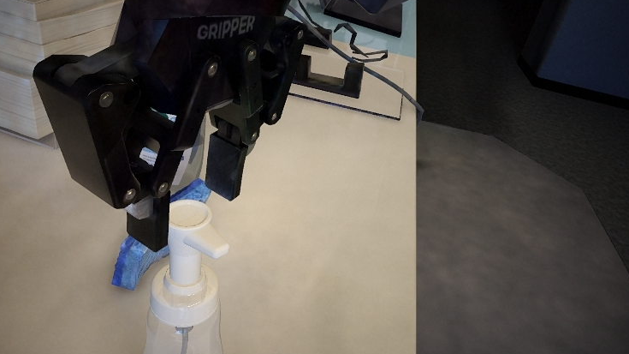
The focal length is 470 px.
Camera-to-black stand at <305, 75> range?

87.4 cm.

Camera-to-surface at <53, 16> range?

55.1 cm.

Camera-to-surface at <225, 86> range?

21.8 cm.

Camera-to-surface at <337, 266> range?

50.7 cm.

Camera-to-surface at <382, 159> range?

71.4 cm.

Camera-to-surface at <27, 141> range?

60.2 cm.

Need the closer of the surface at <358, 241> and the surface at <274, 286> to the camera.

The surface at <274, 286>.

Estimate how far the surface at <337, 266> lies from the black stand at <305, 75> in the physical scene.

46.6 cm.

